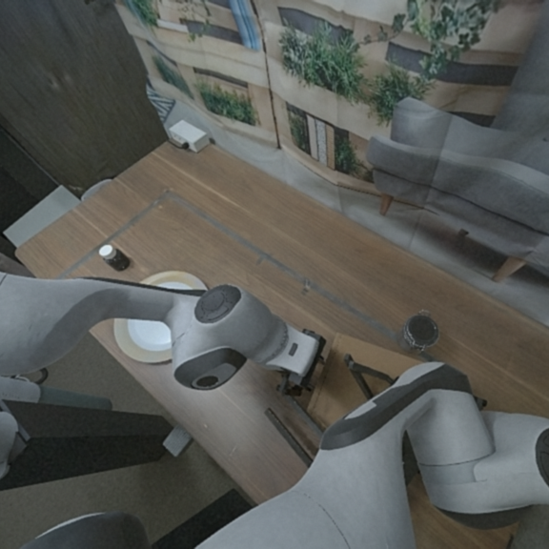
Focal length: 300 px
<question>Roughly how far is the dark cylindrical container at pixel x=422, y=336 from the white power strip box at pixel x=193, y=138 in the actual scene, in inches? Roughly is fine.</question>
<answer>40 inches</answer>
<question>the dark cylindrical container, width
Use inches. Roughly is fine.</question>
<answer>4 inches</answer>
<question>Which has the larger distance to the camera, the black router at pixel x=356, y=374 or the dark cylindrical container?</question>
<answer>The dark cylindrical container</answer>
